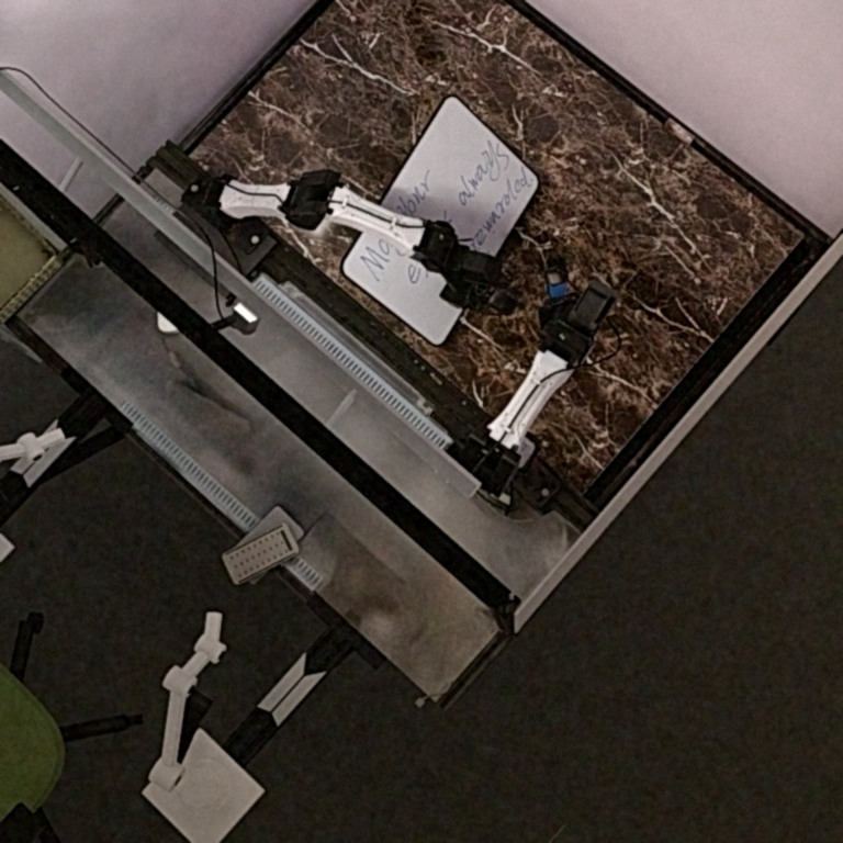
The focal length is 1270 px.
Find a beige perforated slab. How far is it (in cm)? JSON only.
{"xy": [255, 549], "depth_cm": 253.8}
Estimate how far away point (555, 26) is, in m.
2.750
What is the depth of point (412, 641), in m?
2.501
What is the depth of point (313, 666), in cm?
249.3
